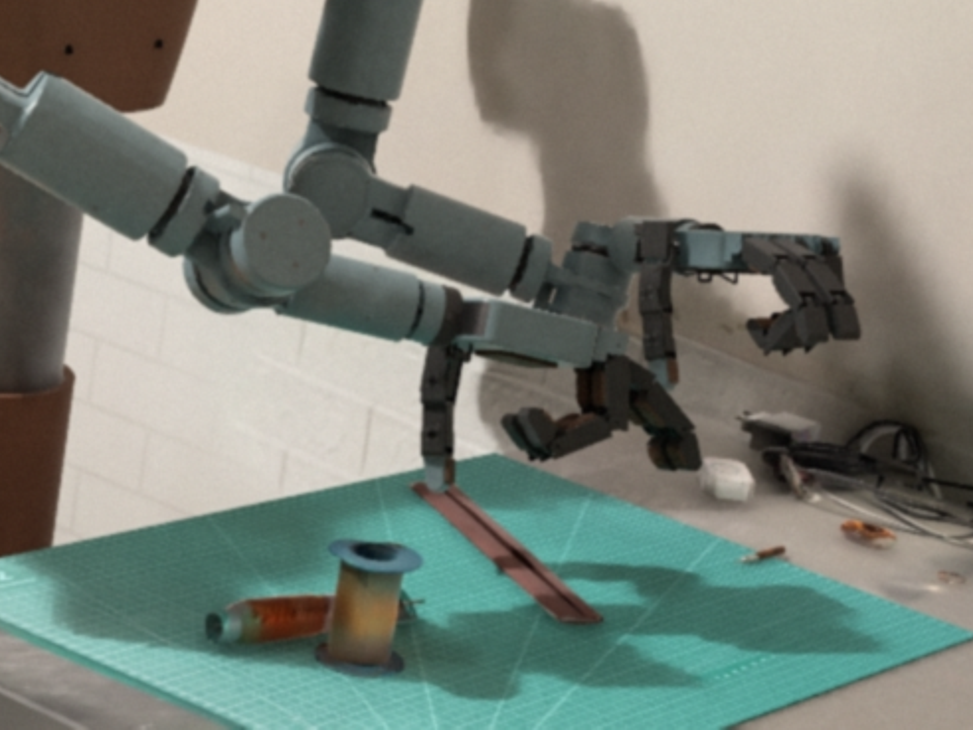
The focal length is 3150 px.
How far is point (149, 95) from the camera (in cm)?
240.4
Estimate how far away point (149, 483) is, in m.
3.176
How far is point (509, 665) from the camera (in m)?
2.050
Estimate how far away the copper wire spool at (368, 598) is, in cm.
200.7
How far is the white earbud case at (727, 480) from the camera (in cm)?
257.3
